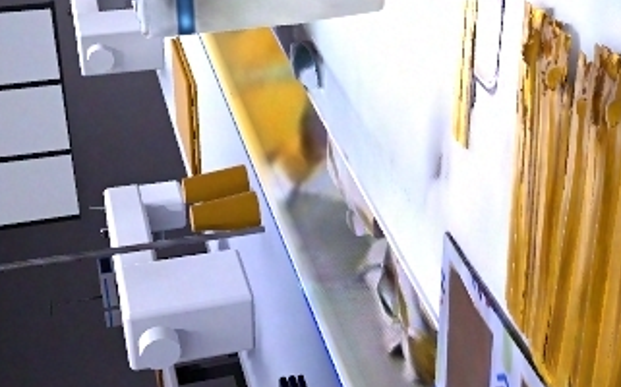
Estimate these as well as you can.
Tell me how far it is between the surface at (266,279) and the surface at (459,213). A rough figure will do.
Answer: about 1.0 m
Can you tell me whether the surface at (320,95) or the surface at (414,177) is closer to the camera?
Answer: the surface at (414,177)
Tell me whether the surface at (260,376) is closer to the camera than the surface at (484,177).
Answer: no
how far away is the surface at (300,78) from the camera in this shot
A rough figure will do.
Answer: about 1.2 m
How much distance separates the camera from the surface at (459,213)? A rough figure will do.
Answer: about 0.8 m
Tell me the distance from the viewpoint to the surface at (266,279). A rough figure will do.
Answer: about 1.8 m
